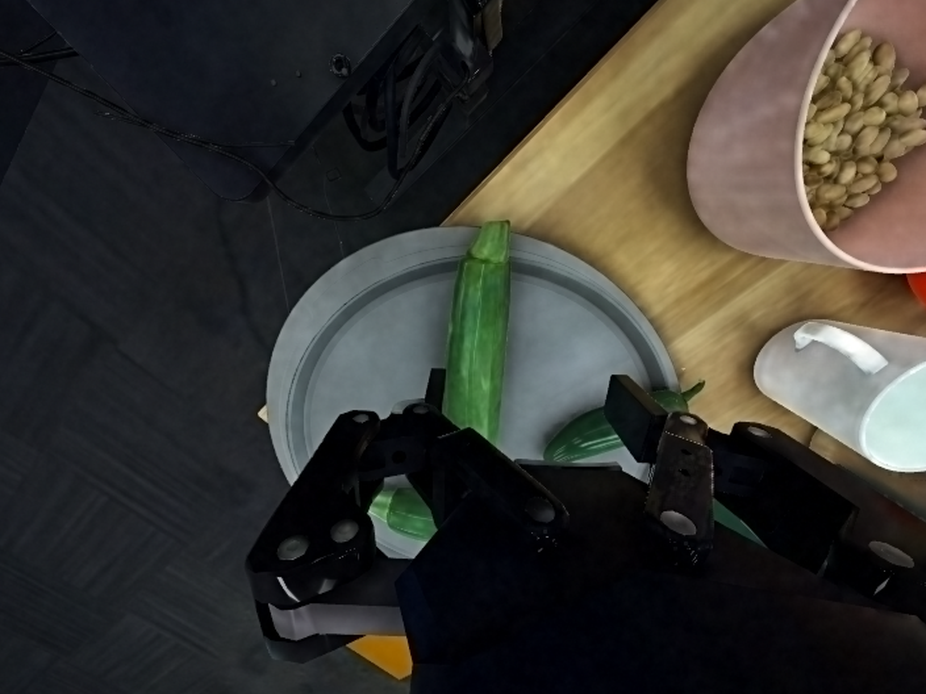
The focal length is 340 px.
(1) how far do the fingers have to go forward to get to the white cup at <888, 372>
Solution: Approx. 0.014 meters.
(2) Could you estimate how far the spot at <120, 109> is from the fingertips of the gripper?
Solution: Approx. 0.251 meters.
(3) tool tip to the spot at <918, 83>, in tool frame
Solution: Right 0.206 meters, up 0.140 meters, forward 0.076 meters.
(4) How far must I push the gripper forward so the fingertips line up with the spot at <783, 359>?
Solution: Approx. 0.067 meters.
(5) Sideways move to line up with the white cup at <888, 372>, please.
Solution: Right 0.188 meters.
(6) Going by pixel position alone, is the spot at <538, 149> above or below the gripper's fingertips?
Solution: Above.
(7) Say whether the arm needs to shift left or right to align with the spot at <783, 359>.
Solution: Right.
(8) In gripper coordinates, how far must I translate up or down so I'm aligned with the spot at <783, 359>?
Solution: Down 0.011 meters.
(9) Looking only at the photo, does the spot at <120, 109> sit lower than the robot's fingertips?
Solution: No.
